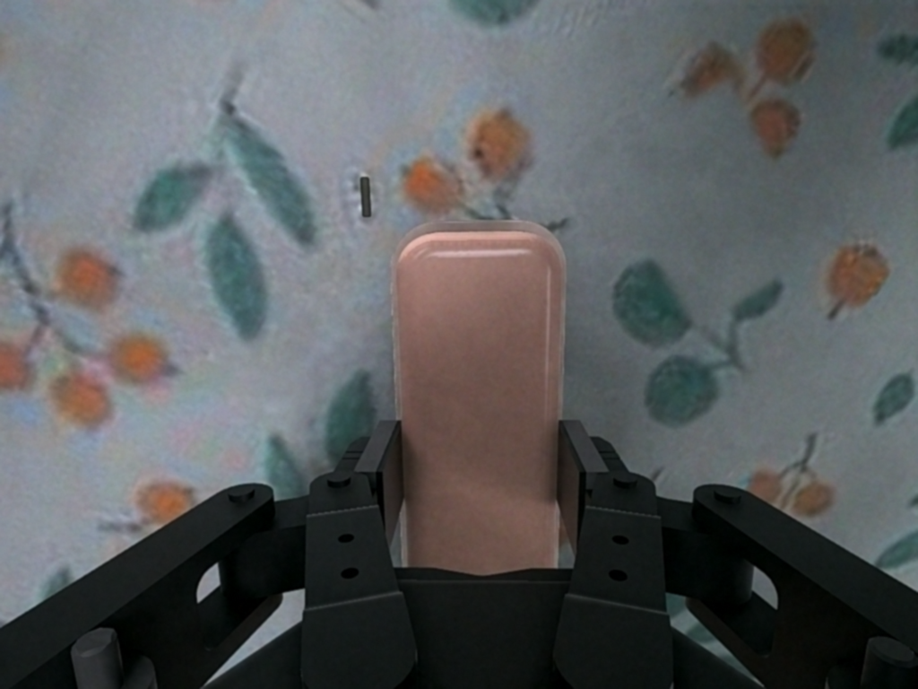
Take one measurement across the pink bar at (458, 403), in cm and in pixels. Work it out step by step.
Actual size ~ 4.2 cm
Edge pixels: (400, 403), (558, 403)
Size in pixels = 558 - 400 = 158 px
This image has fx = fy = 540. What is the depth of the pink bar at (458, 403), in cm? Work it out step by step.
Depth = focal length * actual size / size in pixels = 540 * 4.2 / 158 = 14.4 cm
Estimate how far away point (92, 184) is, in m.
0.17
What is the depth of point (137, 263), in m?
0.18
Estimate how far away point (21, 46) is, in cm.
16.2
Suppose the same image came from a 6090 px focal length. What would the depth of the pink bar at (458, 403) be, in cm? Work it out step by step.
Depth = focal length * actual size / size in pixels = 6090 * 4.2 / 158 = 161.9 cm
